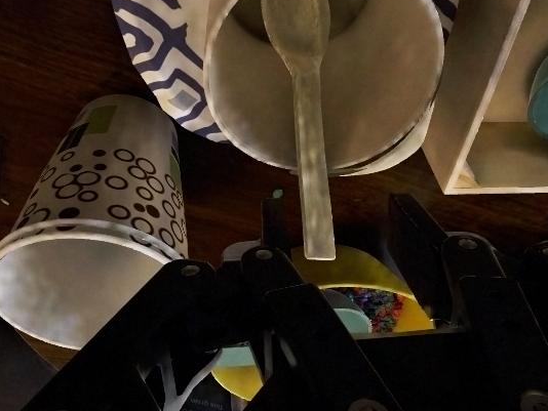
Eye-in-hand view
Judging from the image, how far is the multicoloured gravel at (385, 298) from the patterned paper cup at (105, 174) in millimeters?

~248 mm

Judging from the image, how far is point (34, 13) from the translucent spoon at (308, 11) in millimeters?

~136 mm

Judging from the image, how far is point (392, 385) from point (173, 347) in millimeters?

~61 mm

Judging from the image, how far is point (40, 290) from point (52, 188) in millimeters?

~59 mm

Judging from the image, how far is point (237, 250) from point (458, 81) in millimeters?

~165 mm

